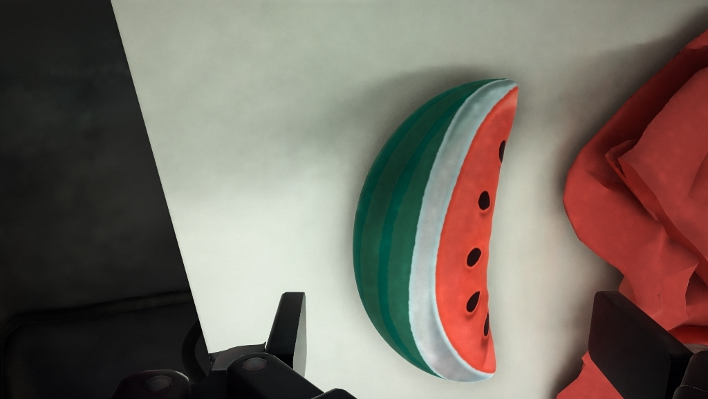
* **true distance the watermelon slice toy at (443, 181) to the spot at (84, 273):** 104.8 cm.
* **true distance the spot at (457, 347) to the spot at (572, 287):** 7.5 cm.
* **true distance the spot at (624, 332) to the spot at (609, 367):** 1.4 cm.
